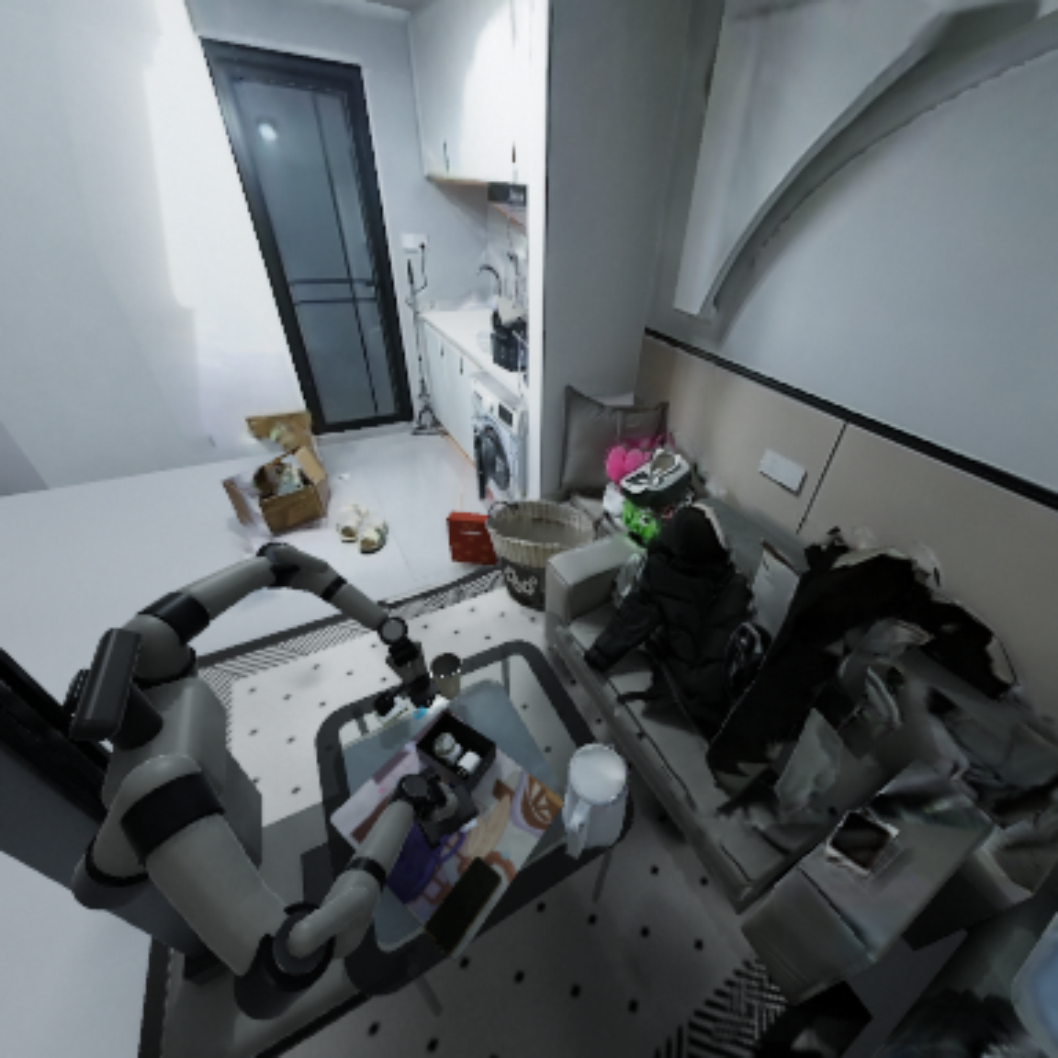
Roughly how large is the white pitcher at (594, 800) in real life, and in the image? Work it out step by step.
Real size ~ 25.9 cm
Edge pixels: (588, 850), (603, 741)
Apparent size = sqrt((603 - 588)**2 + (850 - 741)**2) = 110 px
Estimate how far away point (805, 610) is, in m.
1.243
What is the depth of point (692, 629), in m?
1.528
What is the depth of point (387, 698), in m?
1.080
